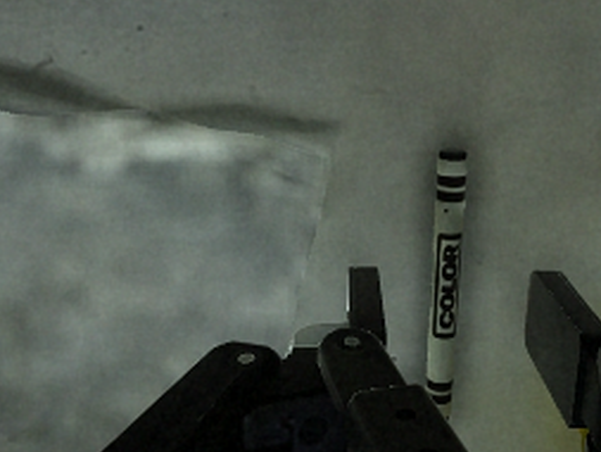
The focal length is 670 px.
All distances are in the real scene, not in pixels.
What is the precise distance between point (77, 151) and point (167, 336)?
5.9 cm

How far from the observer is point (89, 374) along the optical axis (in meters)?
0.21

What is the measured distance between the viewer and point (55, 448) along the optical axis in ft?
0.70

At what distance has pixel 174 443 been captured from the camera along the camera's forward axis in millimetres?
97

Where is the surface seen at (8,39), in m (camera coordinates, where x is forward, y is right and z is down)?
(0.179, -0.075, -0.048)

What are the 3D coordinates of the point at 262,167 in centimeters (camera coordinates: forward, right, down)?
(18.1, -1.0, -1.6)

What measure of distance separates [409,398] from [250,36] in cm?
11.0

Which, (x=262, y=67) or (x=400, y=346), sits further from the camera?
(x=400, y=346)

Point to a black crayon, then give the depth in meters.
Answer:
(443, 250), 0.182 meters

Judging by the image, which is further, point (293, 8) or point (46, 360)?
point (46, 360)

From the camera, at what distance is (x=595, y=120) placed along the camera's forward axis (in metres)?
0.18

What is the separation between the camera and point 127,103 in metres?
0.18

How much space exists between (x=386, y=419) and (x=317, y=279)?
10.2cm

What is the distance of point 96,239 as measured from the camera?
19.1 centimetres

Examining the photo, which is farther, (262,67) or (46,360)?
(46,360)

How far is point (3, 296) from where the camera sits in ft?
0.66

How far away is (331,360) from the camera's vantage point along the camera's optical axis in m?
0.12

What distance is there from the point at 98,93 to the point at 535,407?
15.7 centimetres
